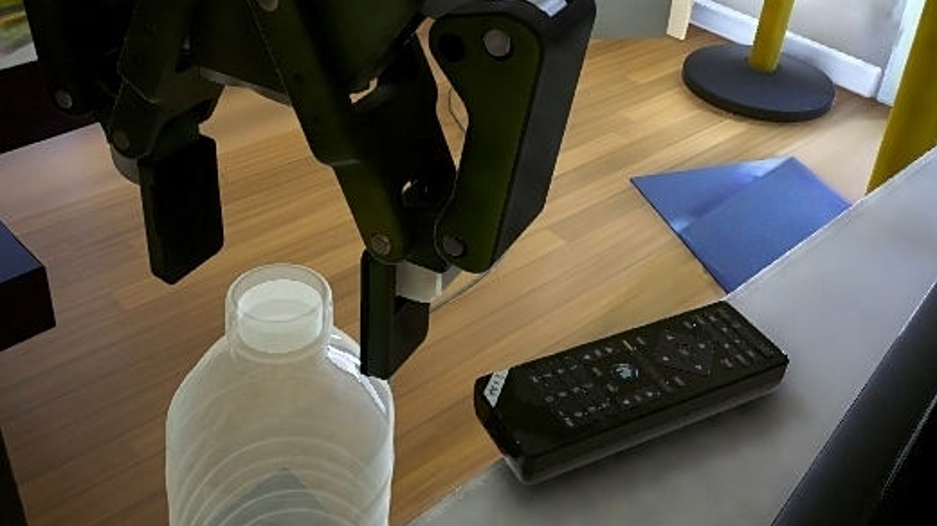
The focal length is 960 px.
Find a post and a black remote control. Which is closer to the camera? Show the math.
Post: pixel (909, 128), depth ≈ 121.2 cm
Black remote control: pixel (602, 375), depth ≈ 47.7 cm
Comparison: 47.7 < 121.2
Closer: black remote control
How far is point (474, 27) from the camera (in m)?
0.174
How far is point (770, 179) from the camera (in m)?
1.930
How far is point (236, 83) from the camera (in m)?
0.214
